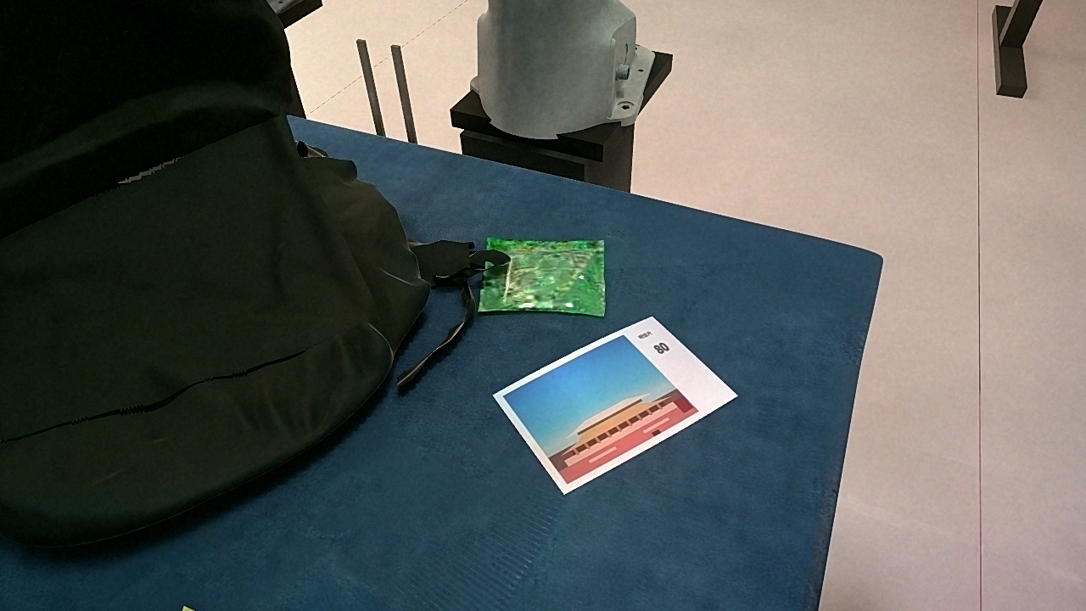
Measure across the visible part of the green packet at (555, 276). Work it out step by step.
Real size: about 9.7 cm
Endpoints: (482, 273), (604, 278)
Apparent size = sqrt((604 - 482)^2 + (278 - 273)^2) = 122 px
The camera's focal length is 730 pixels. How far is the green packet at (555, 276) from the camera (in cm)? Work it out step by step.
Depth = focal length * real size / apparent size = 730 * 9.7 / 122 = 58.0 cm
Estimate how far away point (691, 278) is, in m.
0.579
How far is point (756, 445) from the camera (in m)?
0.465
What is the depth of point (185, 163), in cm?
52.1
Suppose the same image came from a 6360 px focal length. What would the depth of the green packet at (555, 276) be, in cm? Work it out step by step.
Depth = focal length * real size / apparent size = 6360 * 9.7 / 122 = 505.7 cm
